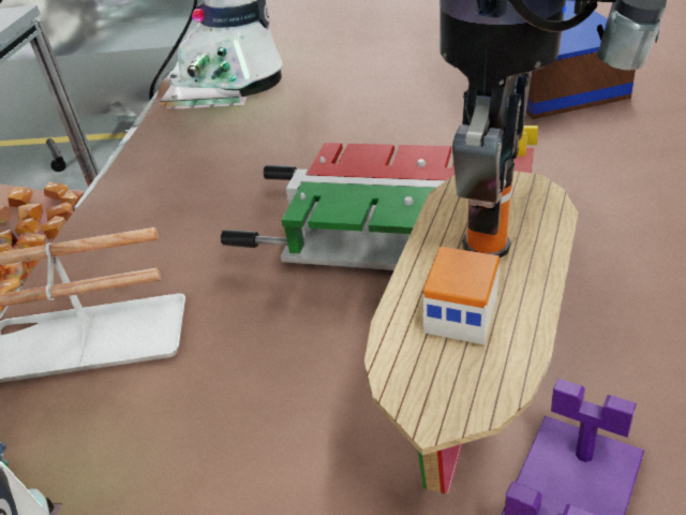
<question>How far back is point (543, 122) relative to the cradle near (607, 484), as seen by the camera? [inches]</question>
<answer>Approximately 21.0 in.</answer>
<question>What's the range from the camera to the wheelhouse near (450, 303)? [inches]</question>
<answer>Approximately 17.5 in.</answer>
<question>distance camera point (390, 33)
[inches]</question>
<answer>Approximately 59.8 in.</answer>
